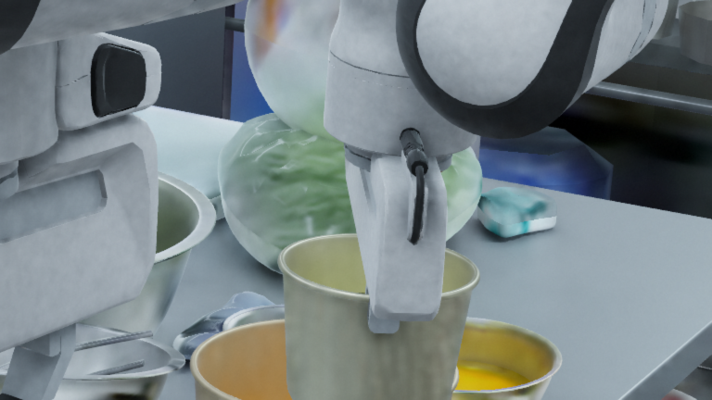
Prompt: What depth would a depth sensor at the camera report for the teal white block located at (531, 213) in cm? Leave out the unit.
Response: 206

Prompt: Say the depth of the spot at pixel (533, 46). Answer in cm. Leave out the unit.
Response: 79

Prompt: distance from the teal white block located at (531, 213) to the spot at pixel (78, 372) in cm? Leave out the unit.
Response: 77

